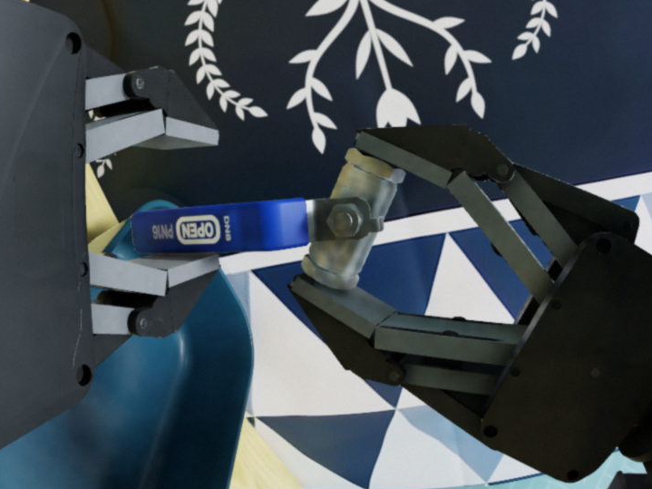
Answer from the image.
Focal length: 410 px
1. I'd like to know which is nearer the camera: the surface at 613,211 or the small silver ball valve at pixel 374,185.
the surface at 613,211
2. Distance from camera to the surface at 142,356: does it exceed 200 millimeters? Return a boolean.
true
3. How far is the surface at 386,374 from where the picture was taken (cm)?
14.6 centimeters
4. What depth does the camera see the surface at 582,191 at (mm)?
117 millimeters
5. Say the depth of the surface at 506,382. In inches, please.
4.5 inches
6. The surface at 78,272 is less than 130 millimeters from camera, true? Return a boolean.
true
